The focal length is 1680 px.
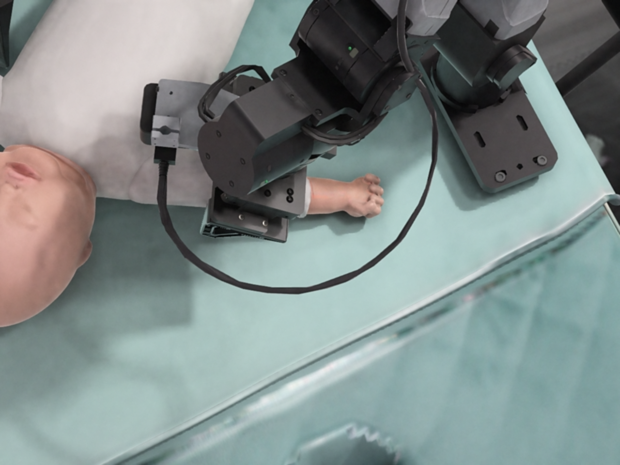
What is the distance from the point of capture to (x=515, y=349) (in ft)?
4.47

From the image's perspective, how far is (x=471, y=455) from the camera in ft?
4.35

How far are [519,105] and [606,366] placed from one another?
22.9 cm

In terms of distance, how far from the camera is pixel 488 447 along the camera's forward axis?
1330mm

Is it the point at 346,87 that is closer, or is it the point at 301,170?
the point at 346,87

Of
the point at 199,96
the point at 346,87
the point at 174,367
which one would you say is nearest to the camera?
the point at 346,87

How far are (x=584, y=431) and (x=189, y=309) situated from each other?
331mm

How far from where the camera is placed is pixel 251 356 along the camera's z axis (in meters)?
1.34

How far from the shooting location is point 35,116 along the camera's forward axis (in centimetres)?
130.4

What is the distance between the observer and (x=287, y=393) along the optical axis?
1.33m

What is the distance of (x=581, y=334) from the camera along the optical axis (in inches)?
53.96

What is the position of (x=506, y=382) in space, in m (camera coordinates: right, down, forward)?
(0.158, 0.121, 1.351)

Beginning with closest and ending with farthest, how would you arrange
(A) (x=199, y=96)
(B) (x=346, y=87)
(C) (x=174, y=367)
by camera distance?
(B) (x=346, y=87), (A) (x=199, y=96), (C) (x=174, y=367)

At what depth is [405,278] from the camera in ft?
4.50

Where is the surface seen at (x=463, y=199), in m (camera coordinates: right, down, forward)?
(0.128, -0.027, 1.400)

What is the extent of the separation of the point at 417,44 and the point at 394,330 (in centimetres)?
30.8

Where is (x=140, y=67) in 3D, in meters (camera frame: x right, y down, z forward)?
(-0.133, -0.129, 1.318)

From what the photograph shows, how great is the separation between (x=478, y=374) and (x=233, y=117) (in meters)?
0.35

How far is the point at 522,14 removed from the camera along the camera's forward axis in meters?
1.25

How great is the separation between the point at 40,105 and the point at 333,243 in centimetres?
26.3

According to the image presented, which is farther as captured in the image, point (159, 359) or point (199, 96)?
point (159, 359)

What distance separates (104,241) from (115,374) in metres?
0.11
